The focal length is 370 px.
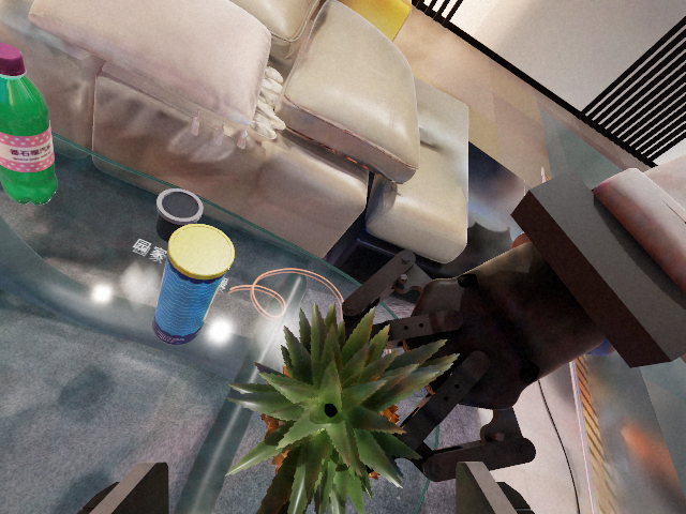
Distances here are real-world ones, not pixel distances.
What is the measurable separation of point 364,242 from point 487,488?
3.440ft

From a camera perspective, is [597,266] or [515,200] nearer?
[597,266]

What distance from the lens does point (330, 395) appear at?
159 mm

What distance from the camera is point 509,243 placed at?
1468mm

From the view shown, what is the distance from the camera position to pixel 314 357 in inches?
7.25

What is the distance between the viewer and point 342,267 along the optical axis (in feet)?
3.988

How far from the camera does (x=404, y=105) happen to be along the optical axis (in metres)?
1.020

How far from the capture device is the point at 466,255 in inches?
51.34

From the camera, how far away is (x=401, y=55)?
123.0 centimetres

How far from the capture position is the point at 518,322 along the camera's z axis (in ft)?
0.649

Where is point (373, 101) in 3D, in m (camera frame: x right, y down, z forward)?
(0.078, -0.398, 0.944)

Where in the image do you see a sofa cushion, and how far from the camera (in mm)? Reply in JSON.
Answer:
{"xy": [342, 97], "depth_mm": 901}

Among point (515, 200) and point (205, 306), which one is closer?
point (205, 306)

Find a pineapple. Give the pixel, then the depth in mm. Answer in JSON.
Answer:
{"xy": [345, 410], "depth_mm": 166}

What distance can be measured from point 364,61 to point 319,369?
3.396ft

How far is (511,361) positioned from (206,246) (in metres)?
0.332

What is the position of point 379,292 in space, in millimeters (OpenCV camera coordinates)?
(23, 22, 231)

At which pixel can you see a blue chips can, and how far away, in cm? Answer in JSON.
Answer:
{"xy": [179, 312], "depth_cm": 45.9}

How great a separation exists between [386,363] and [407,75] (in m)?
1.183

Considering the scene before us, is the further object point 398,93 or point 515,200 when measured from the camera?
point 515,200
